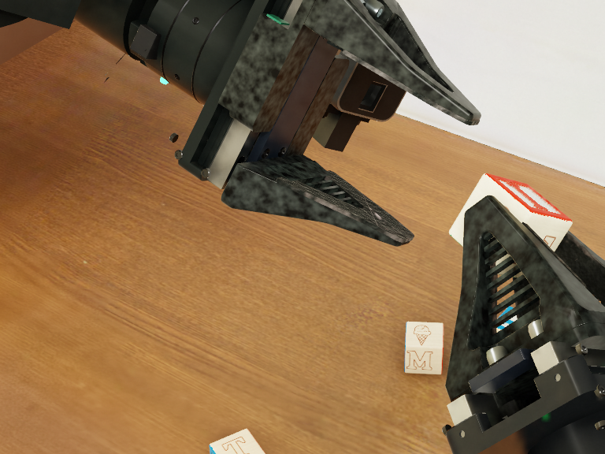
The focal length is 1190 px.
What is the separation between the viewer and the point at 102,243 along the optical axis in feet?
3.610

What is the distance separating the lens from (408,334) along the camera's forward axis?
94.3cm

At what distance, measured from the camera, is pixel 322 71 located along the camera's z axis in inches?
20.85

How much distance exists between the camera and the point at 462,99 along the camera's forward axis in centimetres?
49.5

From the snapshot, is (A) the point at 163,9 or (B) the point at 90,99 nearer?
(A) the point at 163,9

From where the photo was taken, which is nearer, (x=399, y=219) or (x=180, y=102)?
(x=399, y=219)

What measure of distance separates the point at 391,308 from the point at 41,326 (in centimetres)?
29.9

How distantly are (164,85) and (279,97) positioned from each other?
33.00 inches

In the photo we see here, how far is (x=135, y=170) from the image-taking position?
1.194 metres

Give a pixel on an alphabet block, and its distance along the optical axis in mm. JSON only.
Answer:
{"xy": [424, 359], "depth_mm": 939}

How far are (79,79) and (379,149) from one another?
0.369 metres

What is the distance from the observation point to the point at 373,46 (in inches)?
19.02

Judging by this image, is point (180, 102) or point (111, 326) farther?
point (180, 102)

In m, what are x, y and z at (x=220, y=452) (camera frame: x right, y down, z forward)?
(-0.056, 0.154, 0.809)

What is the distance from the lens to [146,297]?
1.037 m

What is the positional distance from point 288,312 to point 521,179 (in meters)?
0.294

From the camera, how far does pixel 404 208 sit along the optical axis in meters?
1.128

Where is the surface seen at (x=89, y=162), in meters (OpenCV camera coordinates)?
(-0.217, -0.065, 1.208)
